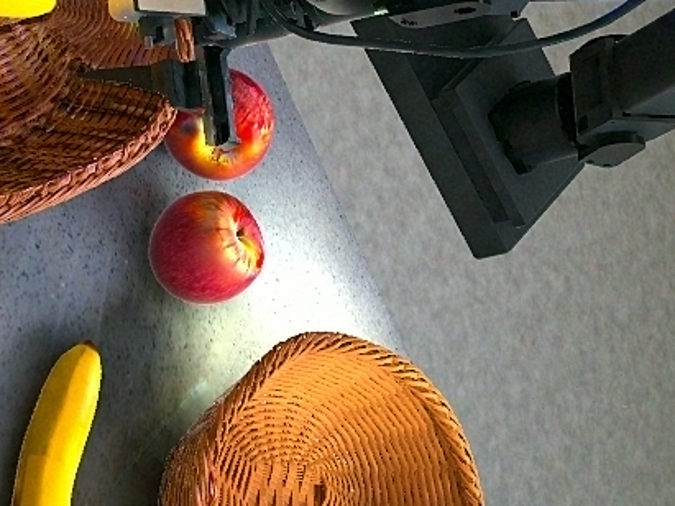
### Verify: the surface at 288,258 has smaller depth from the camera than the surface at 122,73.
no

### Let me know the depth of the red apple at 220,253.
1.57 m

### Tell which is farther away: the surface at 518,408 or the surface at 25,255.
the surface at 518,408

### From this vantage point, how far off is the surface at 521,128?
1.76 m

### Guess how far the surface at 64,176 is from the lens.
1.47 m

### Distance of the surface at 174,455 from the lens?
1.57 m

